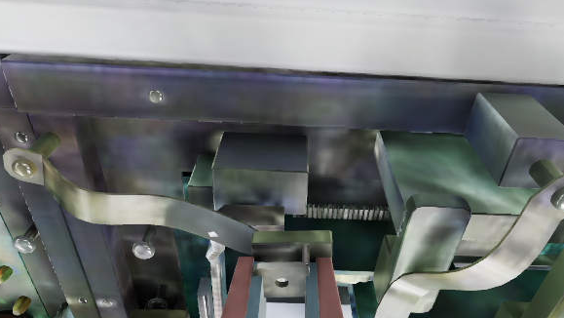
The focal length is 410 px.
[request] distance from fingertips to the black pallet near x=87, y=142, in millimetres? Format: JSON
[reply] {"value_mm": 88}
